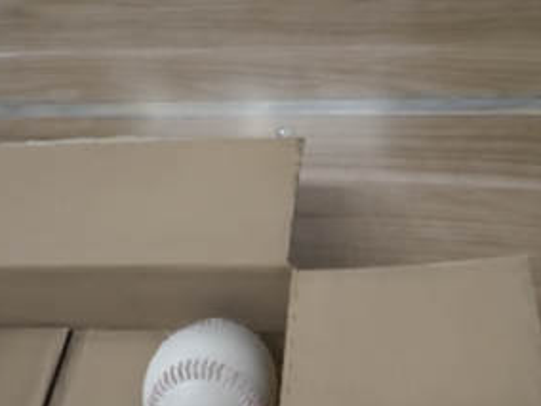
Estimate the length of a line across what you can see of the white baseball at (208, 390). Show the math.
True size: about 6.8 cm
Edges: (142, 390), (275, 390)
Size in pixels = 275 - 142 = 133 px
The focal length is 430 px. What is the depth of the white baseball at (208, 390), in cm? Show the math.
Depth = focal length * true size / size in pixels = 430 * 6.8 / 133 = 22.0 cm
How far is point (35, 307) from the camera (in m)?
0.292
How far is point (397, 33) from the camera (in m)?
0.459
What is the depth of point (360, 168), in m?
0.368
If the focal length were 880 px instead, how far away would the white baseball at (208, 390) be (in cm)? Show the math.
Depth = focal length * true size / size in pixels = 880 * 6.8 / 133 = 45.0 cm
